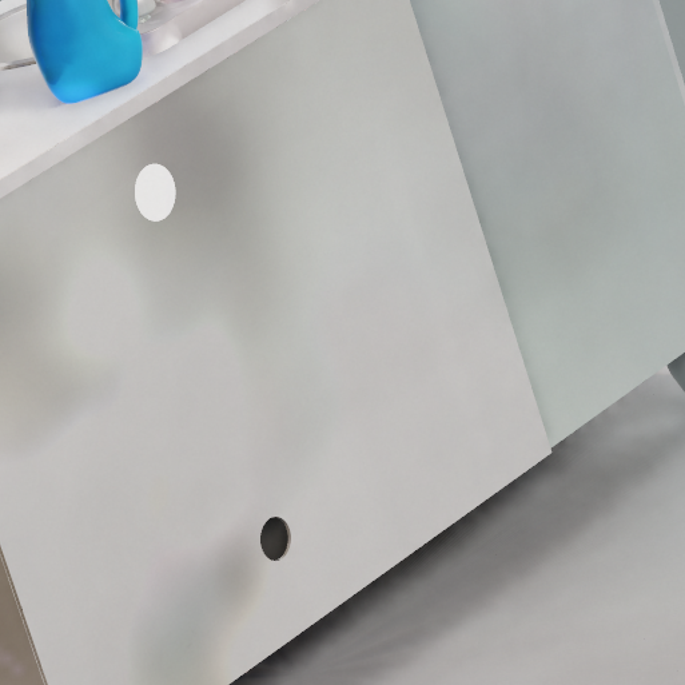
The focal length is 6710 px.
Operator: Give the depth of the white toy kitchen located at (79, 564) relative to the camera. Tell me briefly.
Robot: The white toy kitchen located at (79, 564) has a depth from the camera of 4.29 m.
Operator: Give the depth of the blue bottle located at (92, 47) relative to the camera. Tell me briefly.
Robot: The blue bottle located at (92, 47) has a depth from the camera of 4.34 m.
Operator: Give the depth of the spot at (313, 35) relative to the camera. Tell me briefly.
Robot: The spot at (313, 35) has a depth from the camera of 4.45 m.
